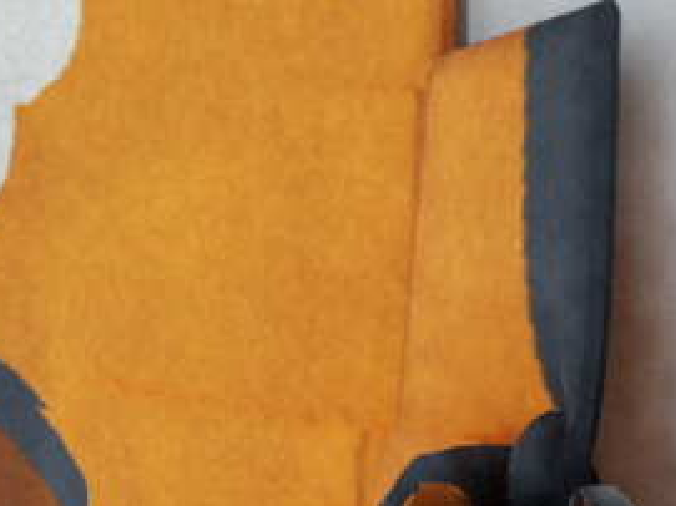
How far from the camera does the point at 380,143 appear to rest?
6.86 inches

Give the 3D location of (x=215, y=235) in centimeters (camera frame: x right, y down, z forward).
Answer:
(-2.3, -0.3, 20.3)

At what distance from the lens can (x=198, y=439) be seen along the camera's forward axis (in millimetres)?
205

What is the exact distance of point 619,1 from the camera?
0.148m

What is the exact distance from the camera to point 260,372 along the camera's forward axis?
0.644ft

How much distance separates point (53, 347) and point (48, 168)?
0.132 ft

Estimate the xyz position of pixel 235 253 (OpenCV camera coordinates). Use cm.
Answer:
(-1.9, 0.1, 19.9)

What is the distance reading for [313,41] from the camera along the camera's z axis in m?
0.182

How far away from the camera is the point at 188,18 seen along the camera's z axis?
8.06 inches

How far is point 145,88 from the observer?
0.701 feet

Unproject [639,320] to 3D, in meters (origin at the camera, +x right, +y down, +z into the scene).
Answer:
(0.046, 0.010, 0.147)

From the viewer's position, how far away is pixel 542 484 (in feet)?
0.380

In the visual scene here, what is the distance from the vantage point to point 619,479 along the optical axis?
150mm
